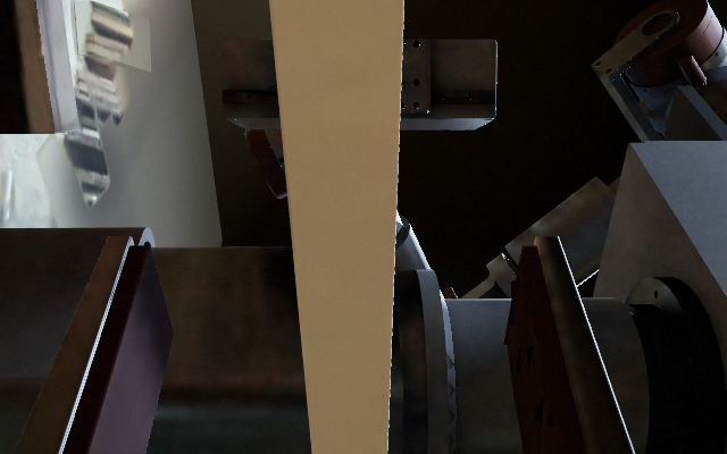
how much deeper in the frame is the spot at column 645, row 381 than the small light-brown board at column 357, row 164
10.3 inches
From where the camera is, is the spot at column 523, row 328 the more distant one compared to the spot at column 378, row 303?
no
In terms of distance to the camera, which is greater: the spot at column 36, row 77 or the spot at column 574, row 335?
the spot at column 36, row 77
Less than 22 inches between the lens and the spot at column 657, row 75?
no
